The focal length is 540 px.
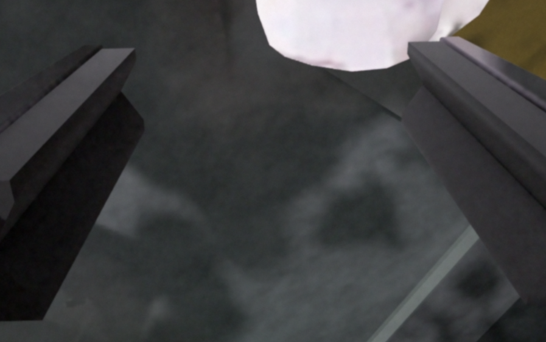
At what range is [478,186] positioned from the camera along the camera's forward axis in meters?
0.089

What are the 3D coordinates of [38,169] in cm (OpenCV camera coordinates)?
(-3.0, 0.0, 6.8)

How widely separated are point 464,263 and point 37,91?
1.166m

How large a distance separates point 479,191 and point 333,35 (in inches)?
2.82

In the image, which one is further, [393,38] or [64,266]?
[393,38]

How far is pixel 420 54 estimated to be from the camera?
0.370 ft

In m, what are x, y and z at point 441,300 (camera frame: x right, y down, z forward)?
(0.369, 0.281, 1.186)

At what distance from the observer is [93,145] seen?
3.96 inches

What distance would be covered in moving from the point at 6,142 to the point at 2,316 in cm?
2.2

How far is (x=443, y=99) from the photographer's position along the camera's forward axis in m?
0.108

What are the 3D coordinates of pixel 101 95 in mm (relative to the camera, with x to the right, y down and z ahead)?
(-31, -14, 95)

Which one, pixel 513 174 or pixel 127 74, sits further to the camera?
pixel 127 74

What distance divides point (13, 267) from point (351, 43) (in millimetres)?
106

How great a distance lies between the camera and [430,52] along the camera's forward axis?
11.2 cm

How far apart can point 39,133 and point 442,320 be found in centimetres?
125.7

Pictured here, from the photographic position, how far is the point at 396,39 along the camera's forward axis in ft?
0.479

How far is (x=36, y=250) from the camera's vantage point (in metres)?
0.072

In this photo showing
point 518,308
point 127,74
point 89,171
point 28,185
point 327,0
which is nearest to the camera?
point 28,185

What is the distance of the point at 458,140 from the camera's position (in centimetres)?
10.1

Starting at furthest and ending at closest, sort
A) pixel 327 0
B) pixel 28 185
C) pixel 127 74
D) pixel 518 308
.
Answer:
1. pixel 518 308
2. pixel 327 0
3. pixel 127 74
4. pixel 28 185

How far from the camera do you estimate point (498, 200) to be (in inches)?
3.25

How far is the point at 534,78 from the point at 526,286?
0.126 feet

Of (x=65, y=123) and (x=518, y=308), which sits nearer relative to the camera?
(x=65, y=123)
